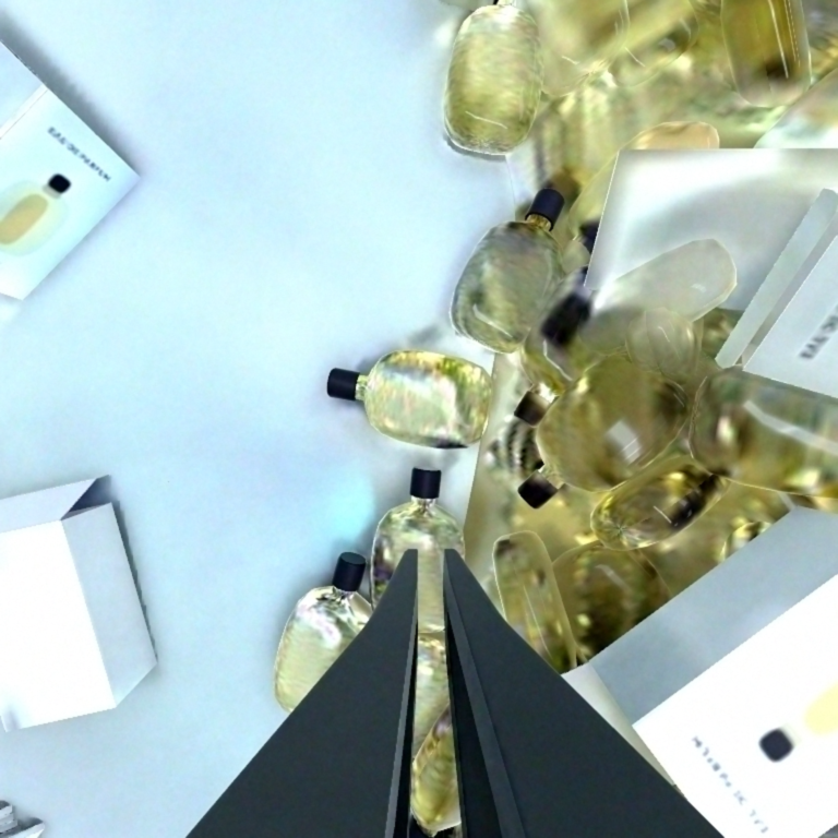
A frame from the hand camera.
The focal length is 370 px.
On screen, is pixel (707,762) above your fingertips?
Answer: No.
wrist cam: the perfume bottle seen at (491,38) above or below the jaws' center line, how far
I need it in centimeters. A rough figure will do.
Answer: Up 17 cm.
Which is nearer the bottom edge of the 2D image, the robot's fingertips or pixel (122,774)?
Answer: Pixel (122,774).
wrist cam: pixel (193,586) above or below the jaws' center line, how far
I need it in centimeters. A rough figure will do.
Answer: Down 8 cm.
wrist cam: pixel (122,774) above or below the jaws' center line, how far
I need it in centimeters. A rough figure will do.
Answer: Down 18 cm.
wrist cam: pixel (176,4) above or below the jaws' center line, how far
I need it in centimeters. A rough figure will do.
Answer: Up 20 cm.
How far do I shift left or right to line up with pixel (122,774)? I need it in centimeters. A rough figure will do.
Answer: Left 16 cm.
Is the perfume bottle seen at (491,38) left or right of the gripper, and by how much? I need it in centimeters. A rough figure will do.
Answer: Right 3 cm.
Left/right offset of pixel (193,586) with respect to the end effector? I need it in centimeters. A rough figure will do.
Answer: Left 12 cm.
